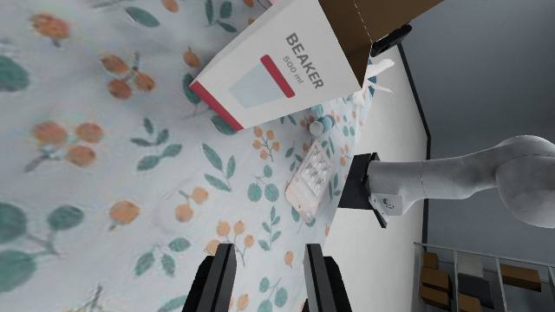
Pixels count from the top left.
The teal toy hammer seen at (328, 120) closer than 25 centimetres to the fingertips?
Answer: no
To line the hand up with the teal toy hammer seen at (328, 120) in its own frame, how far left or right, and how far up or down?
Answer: right 11.9 centimetres, down 4.4 centimetres
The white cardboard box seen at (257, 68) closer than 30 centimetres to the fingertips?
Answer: yes
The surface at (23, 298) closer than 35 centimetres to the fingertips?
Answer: yes
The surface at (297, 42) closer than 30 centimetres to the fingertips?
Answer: yes
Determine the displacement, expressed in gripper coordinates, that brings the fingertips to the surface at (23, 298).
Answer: left 20.2 centimetres, down 8.3 centimetres, forward 2.5 centimetres
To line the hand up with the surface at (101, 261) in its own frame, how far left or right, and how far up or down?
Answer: left 16.9 centimetres, down 8.8 centimetres
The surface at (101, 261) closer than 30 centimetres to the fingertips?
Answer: yes
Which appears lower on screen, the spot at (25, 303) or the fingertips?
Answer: the spot at (25, 303)
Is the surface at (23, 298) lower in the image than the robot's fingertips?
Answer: yes
